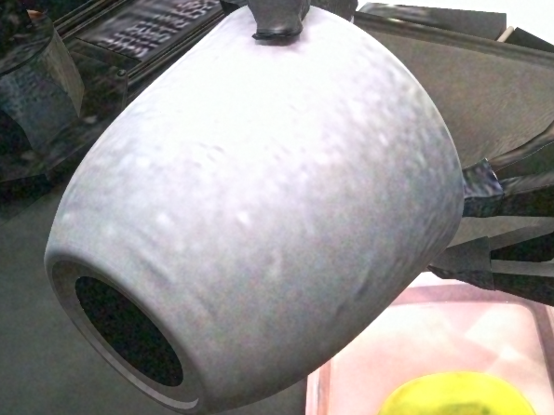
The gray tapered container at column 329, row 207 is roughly 14.5 centimeters across.
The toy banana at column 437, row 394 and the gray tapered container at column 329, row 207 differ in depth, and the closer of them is the gray tapered container.
